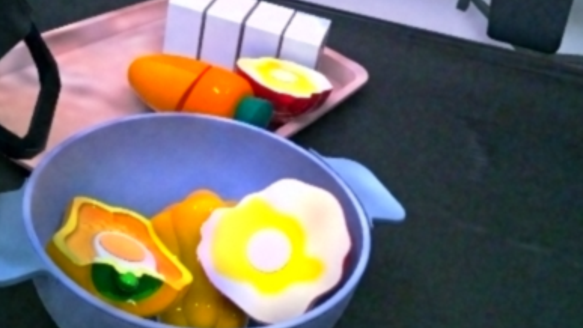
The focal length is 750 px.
Operator: Which one's nearer, the surface at (11, 271) or the surface at (297, 176)?
Robot: The surface at (11, 271)
Operator: Is the surface at (354, 131) out past 90 centimetres from the camera?
Robot: No
Operator: How far is the surface at (508, 101) from where the picture was taken?
Robot: About 50.2 centimetres
Operator: Estimate the depth separation of the surface at (455, 274) relative to the surface at (38, 149).
Robot: About 15.8 centimetres
Operator: How much distance separates the camera from the surface at (383, 35)?
Robot: About 55.0 centimetres
Operator: How distant is the surface at (297, 176) from the surface at (354, 131)?
Robot: About 13.1 centimetres
